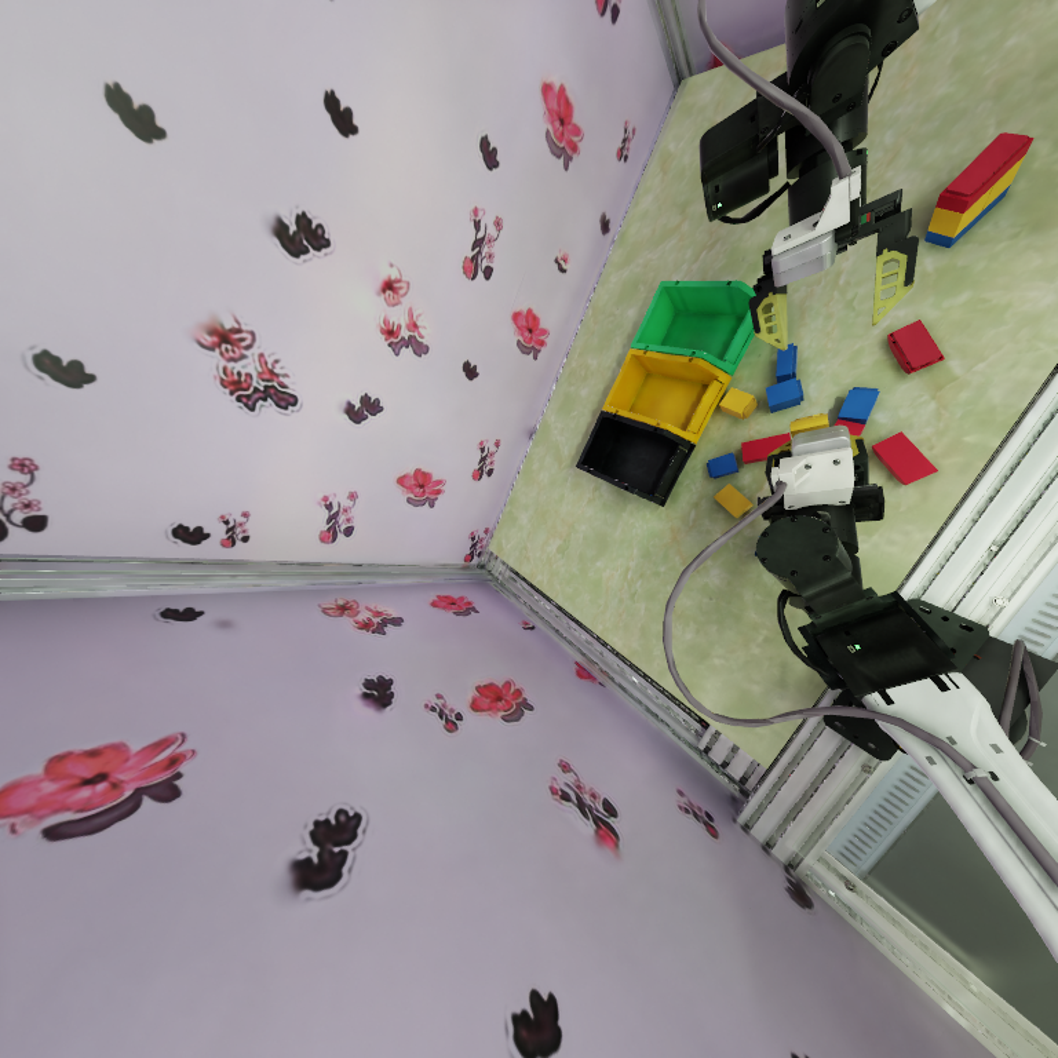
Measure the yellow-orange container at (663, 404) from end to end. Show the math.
Actual size ≈ 18.1 cm
Edge pixels: (620, 372), (714, 407)
Size in the image = sqrt((714 - 620)^2 + (407 - 372)^2) = 100 px
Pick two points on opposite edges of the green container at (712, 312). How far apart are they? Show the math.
Actual size ≈ 12.4 cm
Edge pixels: (688, 356), (708, 281)
Size in the image = sqrt((708 - 688)^2 + (356 - 281)^2) = 78 px
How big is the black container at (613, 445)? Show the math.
Actual size ≈ 18.5 cm
Edge pixels: (589, 434), (679, 476)
Size in the image = sqrt((679 - 589)^2 + (476 - 434)^2) = 99 px
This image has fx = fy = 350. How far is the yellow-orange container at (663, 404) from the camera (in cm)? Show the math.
Depth = focal length * actual size / size in the image = 350 * 18.1 / 100 = 63.4 cm
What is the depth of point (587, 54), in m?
0.612
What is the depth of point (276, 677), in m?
0.454
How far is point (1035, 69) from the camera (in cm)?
42.9
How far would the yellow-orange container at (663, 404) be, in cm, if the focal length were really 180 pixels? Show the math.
Depth = focal length * actual size / size in the image = 180 * 18.1 / 100 = 32.6 cm
